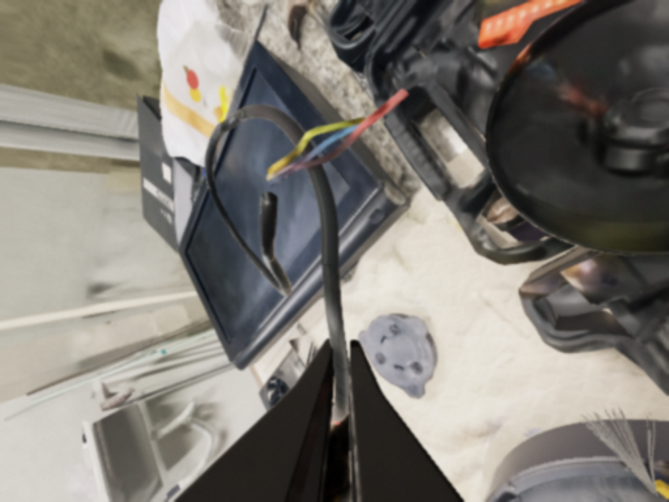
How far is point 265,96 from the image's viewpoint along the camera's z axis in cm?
38.0

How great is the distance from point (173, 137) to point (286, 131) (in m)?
0.50

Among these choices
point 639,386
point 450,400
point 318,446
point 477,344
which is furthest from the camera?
point 450,400

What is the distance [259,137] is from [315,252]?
0.20 metres

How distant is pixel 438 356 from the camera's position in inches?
12.61

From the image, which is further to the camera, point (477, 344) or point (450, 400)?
point (450, 400)

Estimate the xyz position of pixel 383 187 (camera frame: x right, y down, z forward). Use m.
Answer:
(0.050, -0.065, 0.281)

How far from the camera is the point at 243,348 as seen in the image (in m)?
0.51

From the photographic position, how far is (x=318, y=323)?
45.0 centimetres

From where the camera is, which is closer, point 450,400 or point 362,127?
point 362,127

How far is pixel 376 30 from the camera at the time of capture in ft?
0.89

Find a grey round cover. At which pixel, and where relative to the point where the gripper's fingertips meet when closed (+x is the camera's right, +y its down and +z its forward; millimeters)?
(396, 361), offset (73, 97, 232)

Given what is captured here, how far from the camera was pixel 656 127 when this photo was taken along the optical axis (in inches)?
5.70

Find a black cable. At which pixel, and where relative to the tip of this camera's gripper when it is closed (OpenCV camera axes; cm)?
[285, 288], offset (-3.1, -1.7, 5.1)

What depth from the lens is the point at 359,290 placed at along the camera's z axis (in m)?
0.38

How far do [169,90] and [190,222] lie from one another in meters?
0.24

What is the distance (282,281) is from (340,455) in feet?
0.99

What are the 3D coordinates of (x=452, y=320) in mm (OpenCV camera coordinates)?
(130, 77, 304)

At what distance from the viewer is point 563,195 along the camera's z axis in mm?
176
